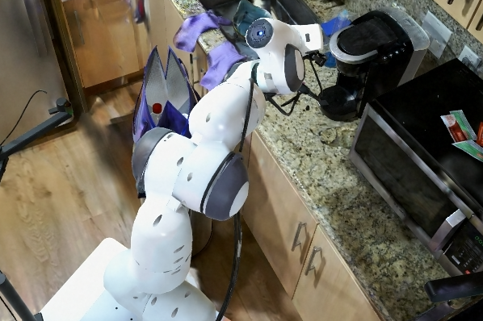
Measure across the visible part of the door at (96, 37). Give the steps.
Actual span ≈ 29.9 cm
Opposite edges: (72, 44), (133, 28)
Apparent span = √((133 − 72)² + (44 − 28)²) = 63 px
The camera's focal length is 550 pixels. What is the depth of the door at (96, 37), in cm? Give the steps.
Depth = focal length × actual span ÷ apparent span = 550 × 29.9 ÷ 63 = 261.0 cm
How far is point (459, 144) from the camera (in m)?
1.368
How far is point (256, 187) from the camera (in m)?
2.068
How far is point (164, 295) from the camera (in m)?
1.070
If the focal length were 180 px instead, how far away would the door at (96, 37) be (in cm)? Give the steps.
Depth = focal length × actual span ÷ apparent span = 180 × 29.9 ÷ 63 = 85.4 cm
